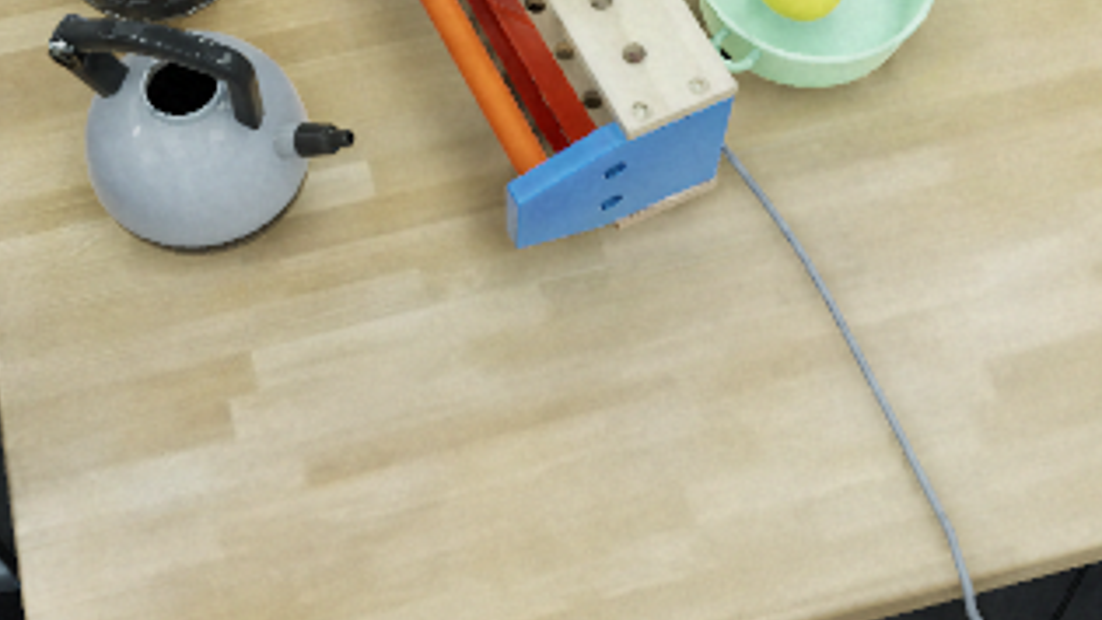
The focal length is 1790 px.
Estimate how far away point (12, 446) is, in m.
1.036
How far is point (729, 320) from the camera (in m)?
1.076
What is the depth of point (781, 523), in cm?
101.8
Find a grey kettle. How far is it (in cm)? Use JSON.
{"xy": [169, 169], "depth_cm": 103.7}
